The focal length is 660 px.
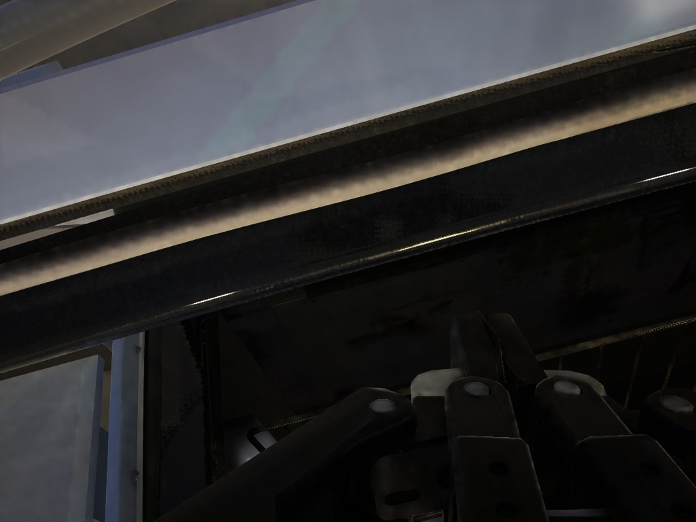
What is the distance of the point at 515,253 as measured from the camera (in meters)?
0.731

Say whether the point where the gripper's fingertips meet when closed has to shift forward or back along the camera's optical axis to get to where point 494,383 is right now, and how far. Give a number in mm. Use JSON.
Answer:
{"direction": "back", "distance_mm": 45}

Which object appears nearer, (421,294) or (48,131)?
(48,131)

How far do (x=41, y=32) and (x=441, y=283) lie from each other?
590 millimetres

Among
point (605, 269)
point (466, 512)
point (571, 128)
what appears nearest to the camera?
point (466, 512)

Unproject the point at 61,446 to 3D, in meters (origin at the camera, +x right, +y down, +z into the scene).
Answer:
(-0.244, 0.158, 0.567)

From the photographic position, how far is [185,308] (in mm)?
251

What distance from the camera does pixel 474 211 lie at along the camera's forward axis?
0.240m

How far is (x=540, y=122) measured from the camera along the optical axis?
0.712 ft

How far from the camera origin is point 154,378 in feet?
2.079

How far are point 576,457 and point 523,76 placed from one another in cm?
10.0

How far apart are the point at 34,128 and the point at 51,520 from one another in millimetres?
461

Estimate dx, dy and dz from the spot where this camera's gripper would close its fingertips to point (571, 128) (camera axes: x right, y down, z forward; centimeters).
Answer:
(3.9, -6.6, 4.5)

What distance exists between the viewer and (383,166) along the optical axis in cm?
22.1

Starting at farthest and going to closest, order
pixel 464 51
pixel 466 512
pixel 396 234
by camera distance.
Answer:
pixel 396 234, pixel 464 51, pixel 466 512

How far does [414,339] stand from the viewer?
2.760 ft

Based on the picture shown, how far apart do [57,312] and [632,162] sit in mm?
218

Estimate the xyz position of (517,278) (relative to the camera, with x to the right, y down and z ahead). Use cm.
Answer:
(19.6, 2.0, 77.0)

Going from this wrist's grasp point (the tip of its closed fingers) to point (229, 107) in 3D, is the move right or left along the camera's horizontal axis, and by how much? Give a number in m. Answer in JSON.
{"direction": "left", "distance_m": 0.064}

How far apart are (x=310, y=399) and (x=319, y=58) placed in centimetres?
81.2

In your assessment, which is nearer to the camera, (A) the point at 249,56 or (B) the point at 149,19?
(A) the point at 249,56

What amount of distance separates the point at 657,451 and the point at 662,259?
2.505 feet

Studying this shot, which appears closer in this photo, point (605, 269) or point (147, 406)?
point (147, 406)

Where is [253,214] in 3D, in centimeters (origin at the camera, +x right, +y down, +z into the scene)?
(-3.2, -1.6, 22.5)

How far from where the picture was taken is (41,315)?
9.88 inches

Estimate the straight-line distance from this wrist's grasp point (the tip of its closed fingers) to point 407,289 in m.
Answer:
0.580

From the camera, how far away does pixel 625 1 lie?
0.159 metres
